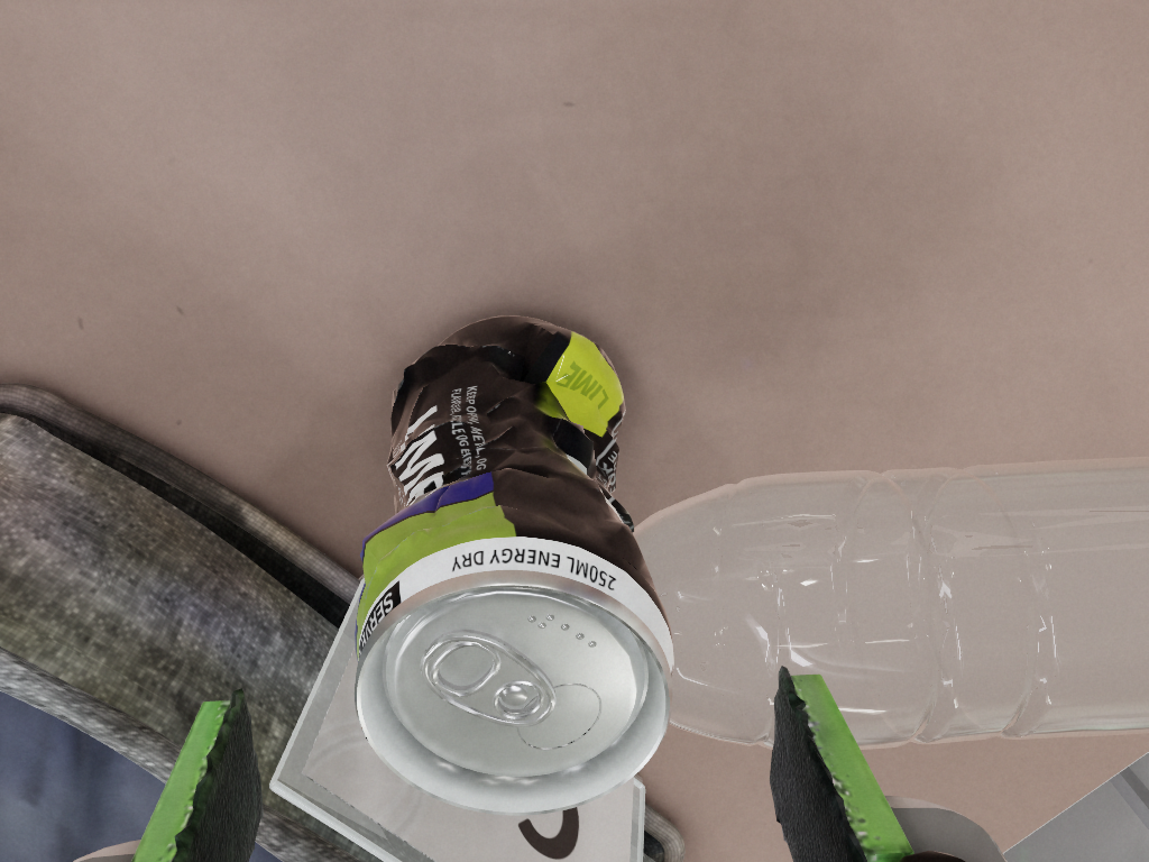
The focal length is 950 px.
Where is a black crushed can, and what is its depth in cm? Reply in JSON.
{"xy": [553, 620], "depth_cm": 15.8}
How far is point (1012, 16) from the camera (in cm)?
24.8
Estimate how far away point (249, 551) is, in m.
0.288
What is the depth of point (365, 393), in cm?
27.7
